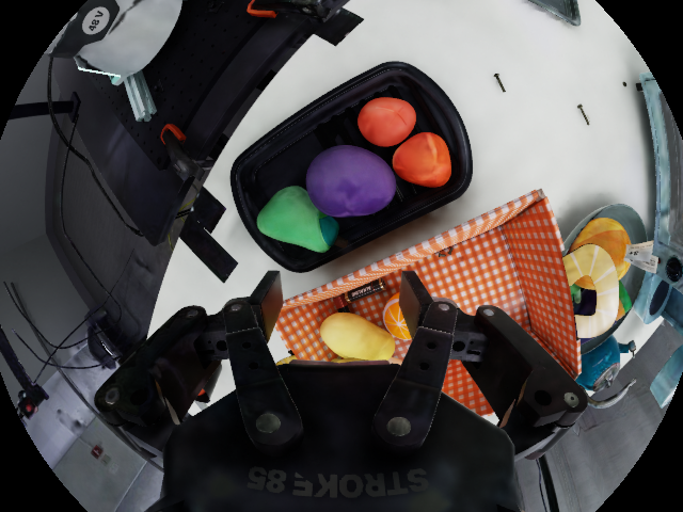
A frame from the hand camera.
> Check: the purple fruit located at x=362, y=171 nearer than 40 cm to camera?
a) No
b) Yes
b
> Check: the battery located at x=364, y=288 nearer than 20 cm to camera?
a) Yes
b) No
b
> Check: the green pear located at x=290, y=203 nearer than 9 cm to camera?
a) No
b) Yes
a
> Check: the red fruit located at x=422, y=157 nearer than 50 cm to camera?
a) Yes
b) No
a
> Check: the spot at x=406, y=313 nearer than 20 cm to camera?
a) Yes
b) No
a
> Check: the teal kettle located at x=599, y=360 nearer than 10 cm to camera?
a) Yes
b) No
b
